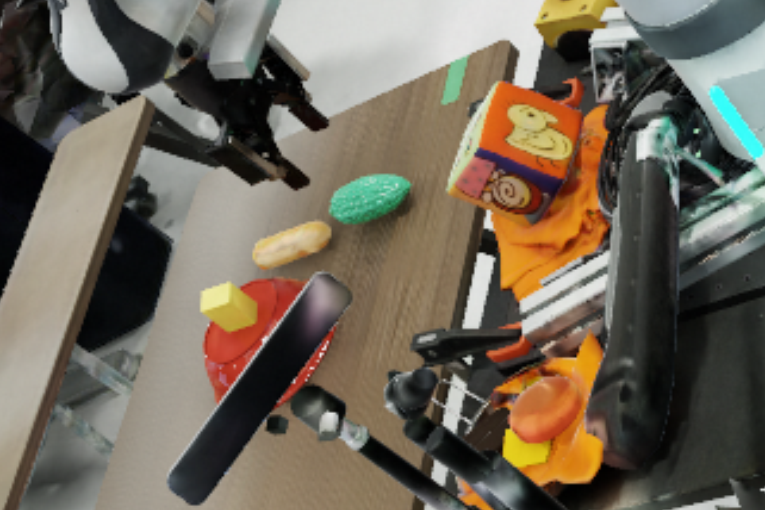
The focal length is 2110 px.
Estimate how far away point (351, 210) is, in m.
2.035
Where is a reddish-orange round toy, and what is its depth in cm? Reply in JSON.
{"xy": [532, 411], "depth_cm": 157.7}
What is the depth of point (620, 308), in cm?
154.9
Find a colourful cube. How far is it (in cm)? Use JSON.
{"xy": [518, 172], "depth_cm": 170.9}
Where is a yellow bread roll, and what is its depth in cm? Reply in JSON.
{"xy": [299, 244], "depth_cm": 208.7}
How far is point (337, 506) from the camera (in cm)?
182.7
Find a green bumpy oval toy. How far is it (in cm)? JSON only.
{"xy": [365, 196], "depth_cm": 202.0}
